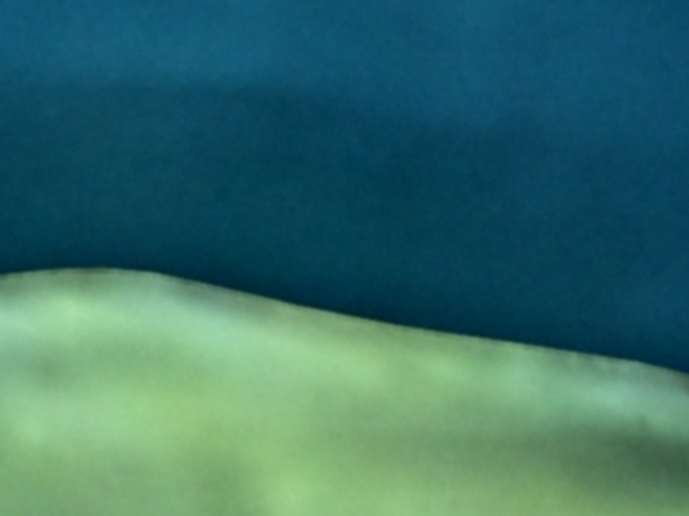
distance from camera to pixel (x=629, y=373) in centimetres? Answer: Approximately 10.4 cm.
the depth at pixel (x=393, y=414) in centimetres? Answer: I'd estimate 10.4 cm.
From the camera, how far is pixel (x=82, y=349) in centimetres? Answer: About 10.1 cm.
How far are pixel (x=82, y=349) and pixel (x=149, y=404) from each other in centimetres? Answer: roughly 0.5 cm
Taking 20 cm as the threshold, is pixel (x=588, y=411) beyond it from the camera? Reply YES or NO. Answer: NO
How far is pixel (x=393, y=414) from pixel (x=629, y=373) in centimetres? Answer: Close to 1.4 cm.
